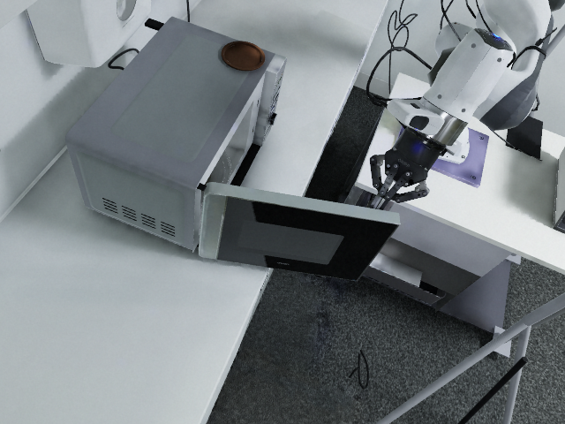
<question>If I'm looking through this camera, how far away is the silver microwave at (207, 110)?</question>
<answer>3.0ft</answer>
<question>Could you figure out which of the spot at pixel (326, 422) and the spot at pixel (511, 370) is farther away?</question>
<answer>the spot at pixel (326, 422)</answer>
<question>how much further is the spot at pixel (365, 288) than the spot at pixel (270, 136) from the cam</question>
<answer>2.7ft</answer>
